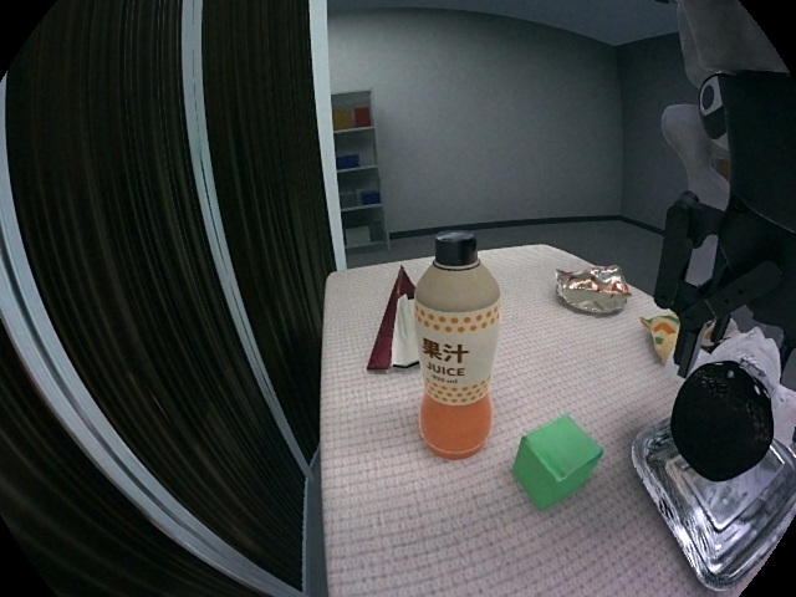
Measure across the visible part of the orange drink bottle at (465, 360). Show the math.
Actual size ≈ 5.5 cm
Edges: (419, 360), (494, 360)
Size in pixels = 494 − 419 = 75 px
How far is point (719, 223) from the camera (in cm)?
7.9
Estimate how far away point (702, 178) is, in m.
0.381
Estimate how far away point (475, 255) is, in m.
0.195
